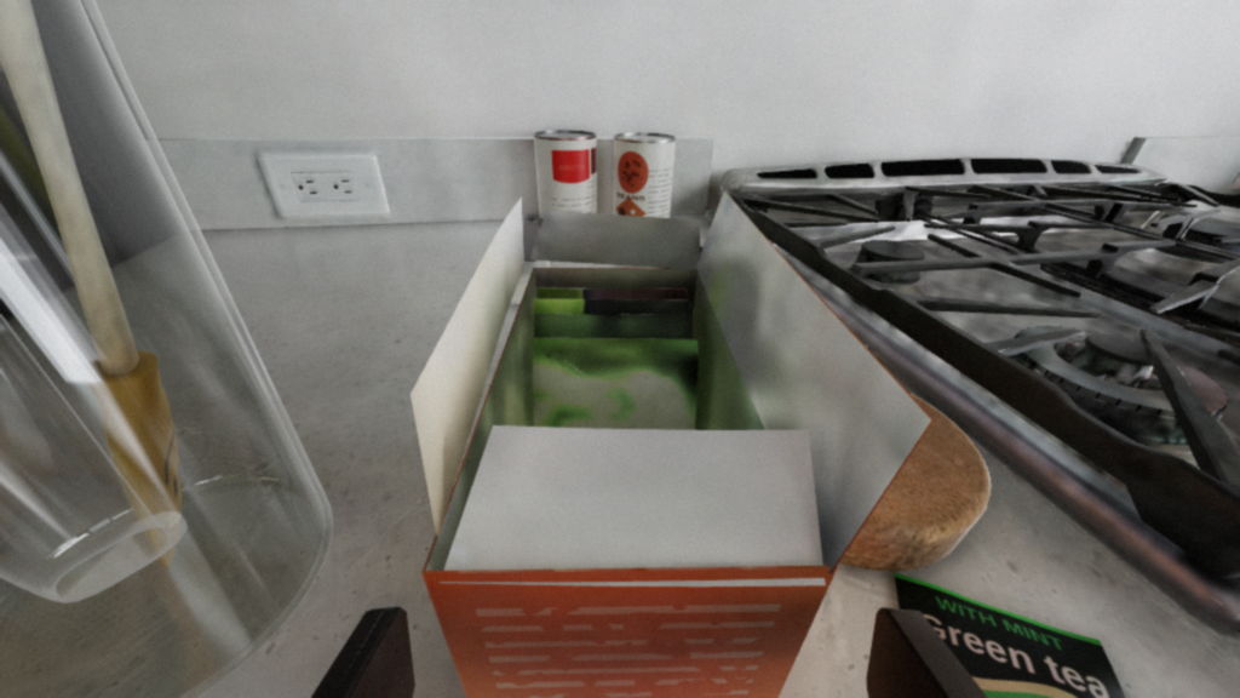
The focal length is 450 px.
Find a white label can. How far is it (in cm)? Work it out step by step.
Position in the image: (648, 165)
Edges: (614, 172), (673, 176)
Apparent size = √((673 - 614)² + (176 - 172)²) = 59 px
Physical size ≈ 7.1 cm
Depth = focal length × physical size / apparent size = 450 × 7.1 / 59 = 54.2 cm
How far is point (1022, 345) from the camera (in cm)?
27.1
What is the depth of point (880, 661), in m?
0.082
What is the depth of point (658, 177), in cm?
53.3
